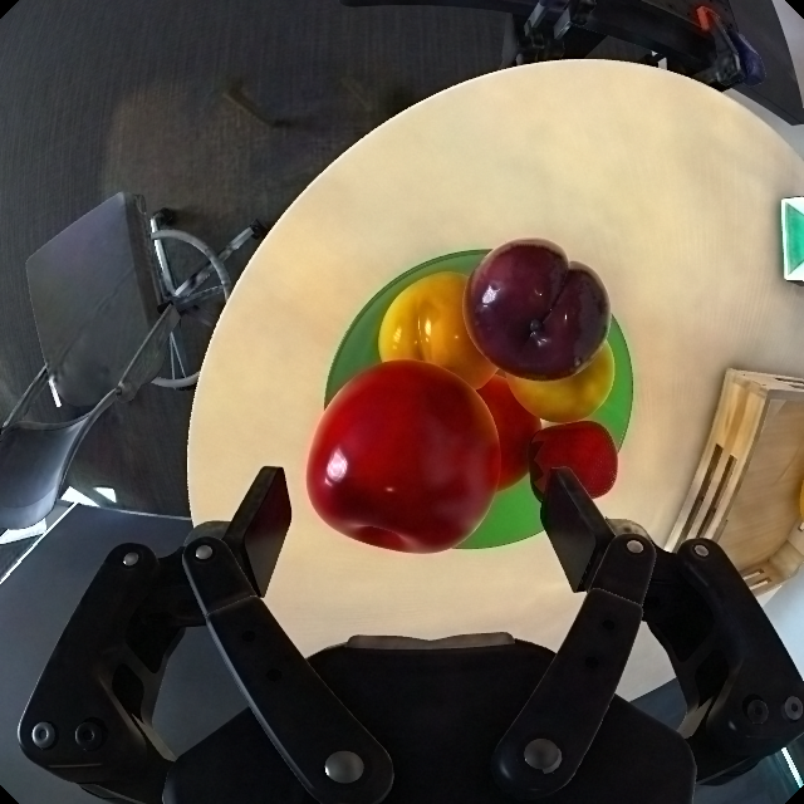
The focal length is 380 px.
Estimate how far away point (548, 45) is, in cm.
23.6
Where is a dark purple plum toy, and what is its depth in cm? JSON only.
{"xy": [525, 305], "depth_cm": 11.2}
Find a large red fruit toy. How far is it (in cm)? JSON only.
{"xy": [420, 429], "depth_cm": 12.4}
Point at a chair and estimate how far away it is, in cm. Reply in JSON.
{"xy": [78, 275], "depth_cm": 62.1}
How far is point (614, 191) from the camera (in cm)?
20.5
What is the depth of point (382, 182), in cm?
20.8
